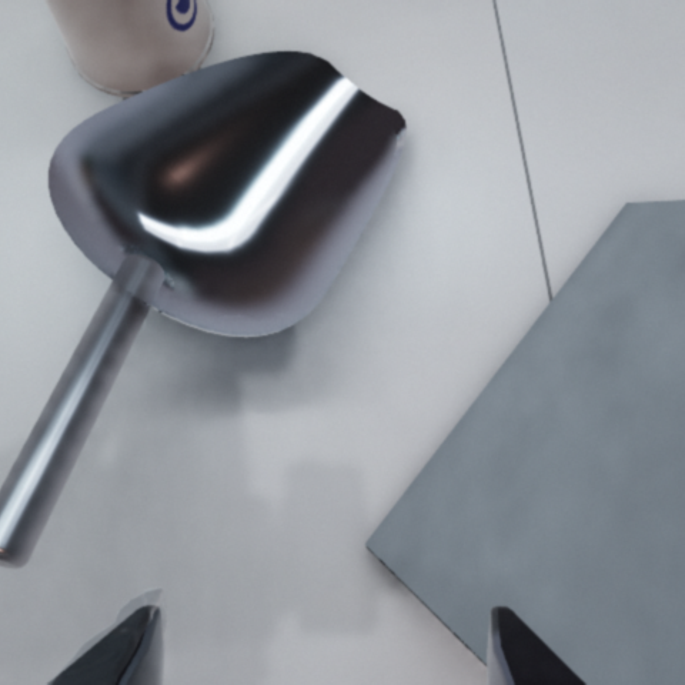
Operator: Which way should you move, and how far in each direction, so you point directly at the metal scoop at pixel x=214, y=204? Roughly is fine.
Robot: 0.07 m to the left, 0.03 m up
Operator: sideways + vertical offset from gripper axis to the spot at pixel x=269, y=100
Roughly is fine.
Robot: 0.04 m to the left, 0.07 m up
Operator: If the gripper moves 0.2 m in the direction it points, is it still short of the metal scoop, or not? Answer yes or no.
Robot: Yes
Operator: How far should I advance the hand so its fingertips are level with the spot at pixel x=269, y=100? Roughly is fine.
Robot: 0.26 m
